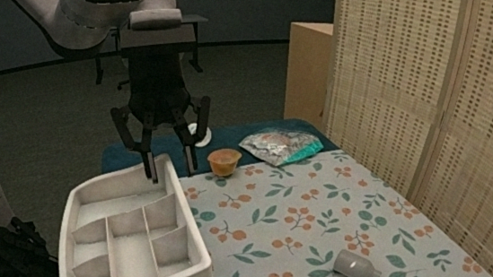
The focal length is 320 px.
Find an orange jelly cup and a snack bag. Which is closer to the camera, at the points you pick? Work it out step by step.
Orange jelly cup: pixel (223, 161), depth ≈ 80.8 cm
Snack bag: pixel (302, 146), depth ≈ 96.1 cm
Depths: 80.8 < 96.1
Closer to the camera: orange jelly cup
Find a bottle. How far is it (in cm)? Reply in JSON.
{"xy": [363, 272], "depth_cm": 53.0}
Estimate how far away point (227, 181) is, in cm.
82.8
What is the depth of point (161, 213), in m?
0.38
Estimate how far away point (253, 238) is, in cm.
65.0
